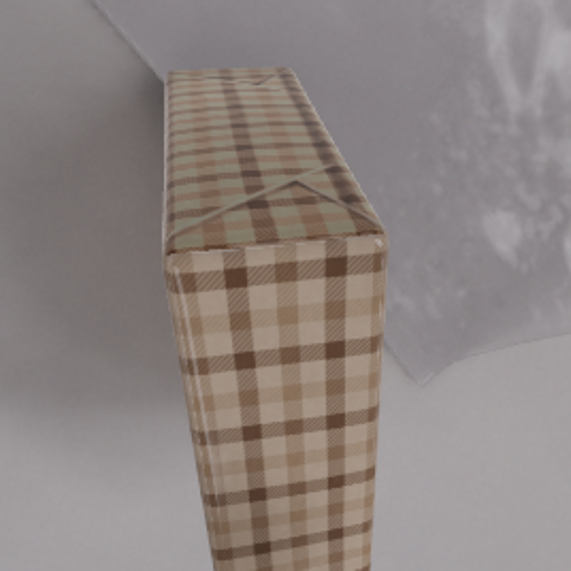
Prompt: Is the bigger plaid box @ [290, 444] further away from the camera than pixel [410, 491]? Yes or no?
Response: no

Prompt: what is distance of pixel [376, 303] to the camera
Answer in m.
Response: Estimated at 0.108 m.

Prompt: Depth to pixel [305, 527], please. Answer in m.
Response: 0.130 m or so.

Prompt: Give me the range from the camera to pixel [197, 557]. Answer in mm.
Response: Approximately 274 mm.

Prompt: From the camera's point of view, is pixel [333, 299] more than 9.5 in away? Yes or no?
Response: no

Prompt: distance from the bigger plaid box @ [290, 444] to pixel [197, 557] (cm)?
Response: I get 17.6 cm.

